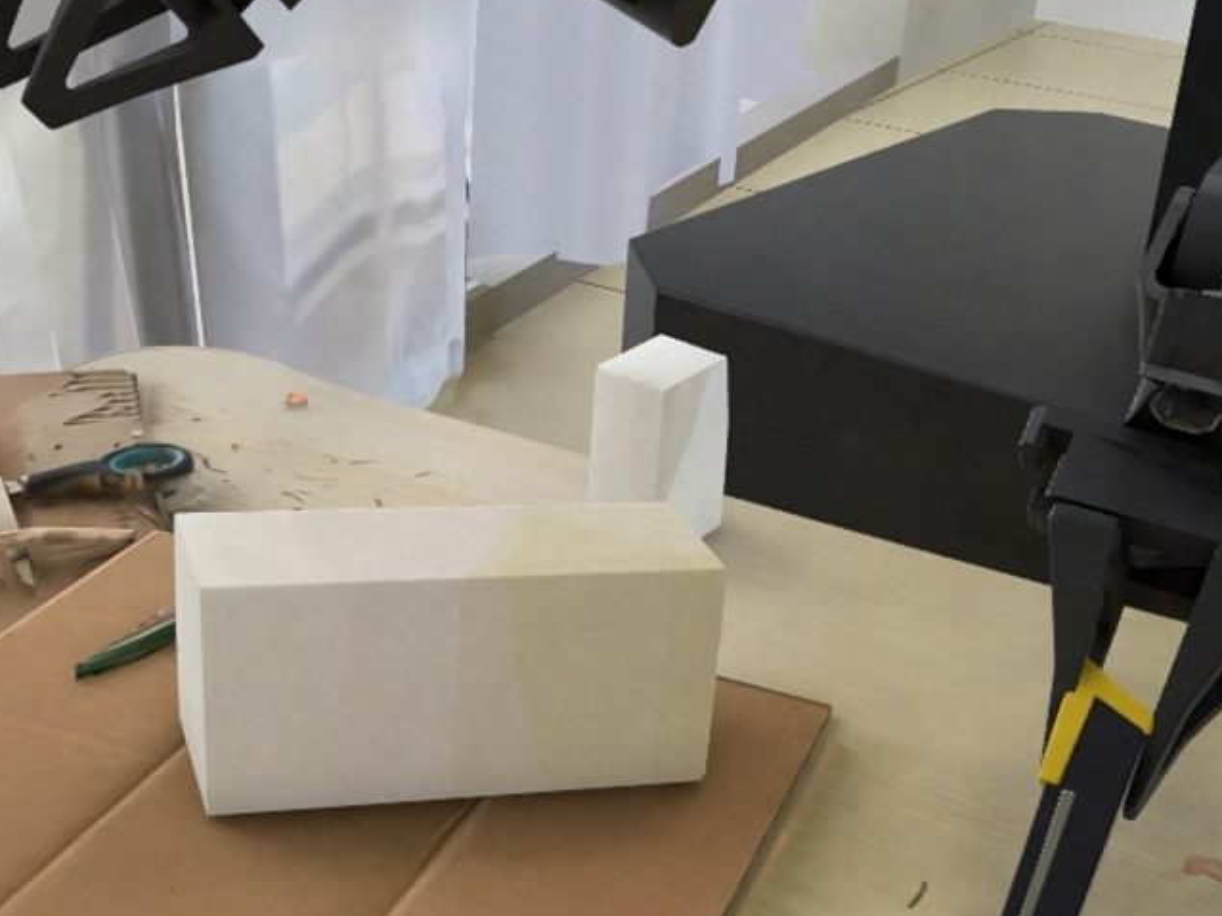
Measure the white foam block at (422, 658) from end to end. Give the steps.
Real size ≈ 15.6 cm
Endpoints: (177, 664), (719, 651)
Size in the image = sqrt((719 - 177)^2 + (664 - 651)^2) = 542 px
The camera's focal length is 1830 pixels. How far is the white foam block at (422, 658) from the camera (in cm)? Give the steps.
Distance = focal length * real size / size in the image = 1830 * 15.6 / 542 = 52.7 cm
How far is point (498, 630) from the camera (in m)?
0.523
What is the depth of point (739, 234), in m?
1.049
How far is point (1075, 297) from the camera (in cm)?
100.2
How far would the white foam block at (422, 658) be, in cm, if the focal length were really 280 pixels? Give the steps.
Distance = focal length * real size / size in the image = 280 * 15.6 / 542 = 8.1 cm
